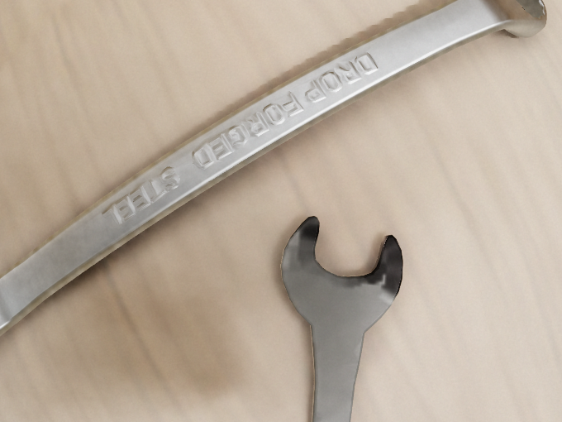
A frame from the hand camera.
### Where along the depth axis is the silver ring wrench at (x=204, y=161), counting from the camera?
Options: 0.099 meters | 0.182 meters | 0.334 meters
0.099 meters

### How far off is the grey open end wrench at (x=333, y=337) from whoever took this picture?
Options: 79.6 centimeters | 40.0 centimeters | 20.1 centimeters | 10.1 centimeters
10.1 centimeters

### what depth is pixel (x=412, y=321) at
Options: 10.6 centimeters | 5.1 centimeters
10.6 centimeters

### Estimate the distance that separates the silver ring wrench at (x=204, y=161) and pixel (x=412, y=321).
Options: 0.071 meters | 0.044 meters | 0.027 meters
0.071 meters

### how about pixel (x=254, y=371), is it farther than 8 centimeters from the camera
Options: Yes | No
Yes

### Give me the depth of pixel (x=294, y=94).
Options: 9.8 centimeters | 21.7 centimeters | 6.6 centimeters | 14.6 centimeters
9.8 centimeters

